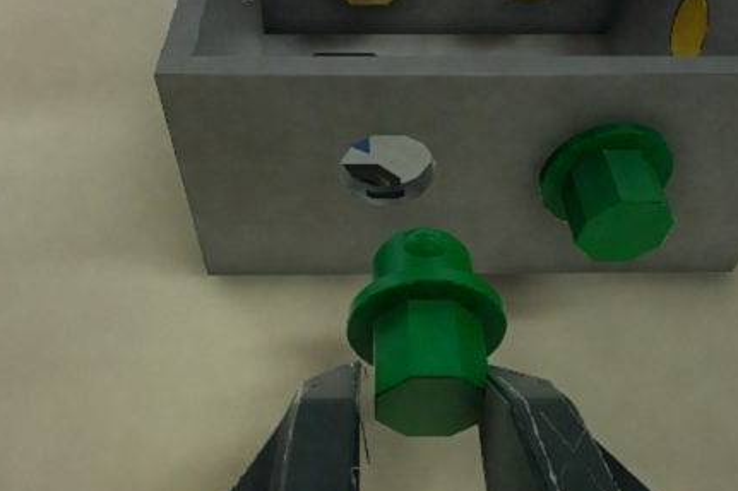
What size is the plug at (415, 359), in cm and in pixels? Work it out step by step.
True size ≈ 3.3 cm
Endpoints: (396, 430), (451, 234)
Size in the image = sqrt((451 - 396)^2 + (430 - 234)^2) = 204 px
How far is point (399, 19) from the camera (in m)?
0.218
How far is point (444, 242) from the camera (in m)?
0.109
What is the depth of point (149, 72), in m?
0.214
